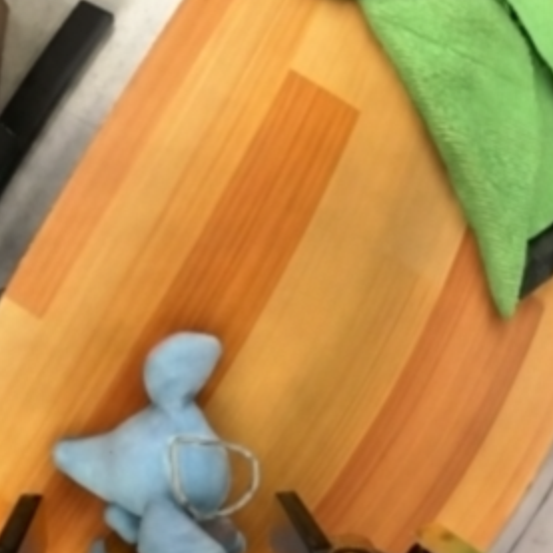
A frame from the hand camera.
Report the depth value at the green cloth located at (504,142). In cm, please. ~17.0 centimetres
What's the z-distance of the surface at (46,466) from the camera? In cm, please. ~13.6 centimetres
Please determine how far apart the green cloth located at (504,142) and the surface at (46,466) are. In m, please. ~0.210 metres
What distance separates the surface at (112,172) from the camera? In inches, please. ~5.4 inches
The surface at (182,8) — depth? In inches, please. ~5.5 inches
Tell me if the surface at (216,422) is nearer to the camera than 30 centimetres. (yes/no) Yes
